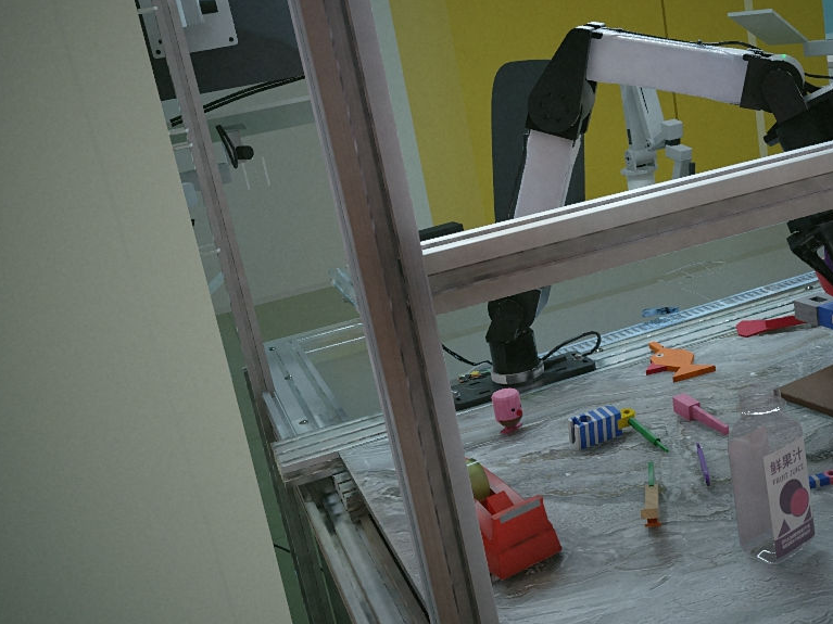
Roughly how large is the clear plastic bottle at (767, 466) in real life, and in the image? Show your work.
Actual size ≈ 15.1 cm
Endpoints: (757, 382), (780, 562)
Size in the image = sqrt((780 - 757)^2 + (562 - 382)^2) = 181 px
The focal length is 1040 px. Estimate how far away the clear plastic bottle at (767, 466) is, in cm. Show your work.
Depth = focal length * actual size / size in the image = 1040 * 15.1 / 181 = 86.8 cm
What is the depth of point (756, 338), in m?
1.40
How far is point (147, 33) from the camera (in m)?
1.43
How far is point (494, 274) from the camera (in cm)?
49.7
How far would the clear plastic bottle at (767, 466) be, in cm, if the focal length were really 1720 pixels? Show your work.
Depth = focal length * actual size / size in the image = 1720 * 15.1 / 181 = 143.5 cm
